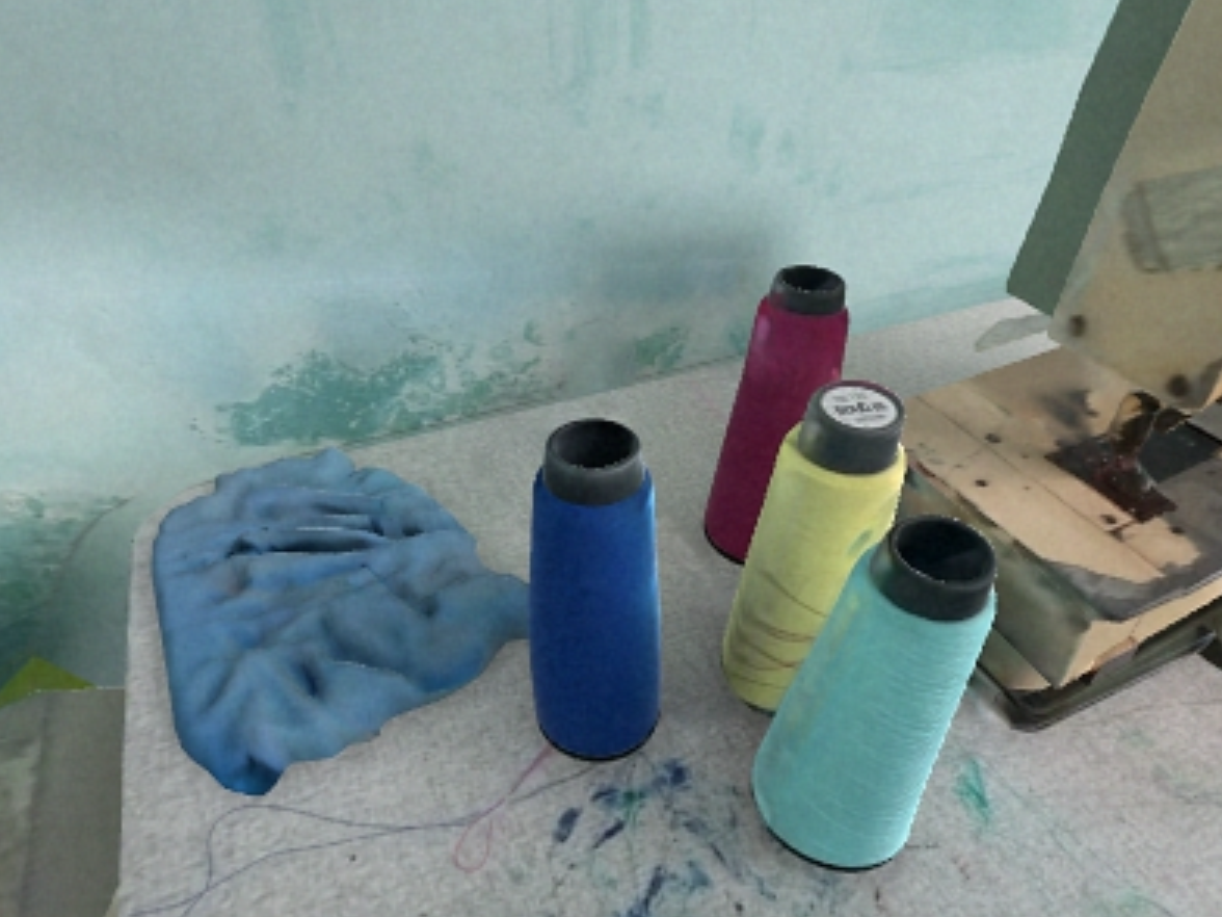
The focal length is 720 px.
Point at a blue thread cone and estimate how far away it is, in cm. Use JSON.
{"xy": [606, 709], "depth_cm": 31.8}
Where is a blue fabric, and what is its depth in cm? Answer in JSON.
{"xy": [282, 647], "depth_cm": 36.8}
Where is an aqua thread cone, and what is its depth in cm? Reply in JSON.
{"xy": [874, 765], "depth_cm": 25.8}
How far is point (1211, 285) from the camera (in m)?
0.271
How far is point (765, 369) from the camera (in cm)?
36.6
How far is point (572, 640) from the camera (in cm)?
29.2
